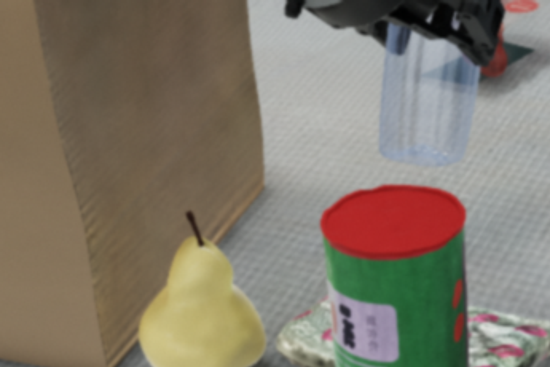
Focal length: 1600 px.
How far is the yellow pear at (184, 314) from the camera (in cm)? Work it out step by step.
True span ≈ 7.1 cm
Edges: (142, 347), (232, 278)
Span in pixels = sqrt((232 - 142)^2 + (347 - 278)^2) = 113 px
Distance = focal length * true span / span in pixels = 1600 * 7.1 / 113 = 100.5 cm
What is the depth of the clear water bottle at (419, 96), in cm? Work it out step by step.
True span ≈ 6.2 cm
Edges: (383, 90), (474, 105)
Span in pixels = sqrt((474 - 383)^2 + (105 - 90)^2) = 92 px
Distance = focal length * true span / span in pixels = 1600 * 6.2 / 92 = 107.8 cm
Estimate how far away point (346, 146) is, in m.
1.277
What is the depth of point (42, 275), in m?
1.005
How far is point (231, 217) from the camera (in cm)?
117.6
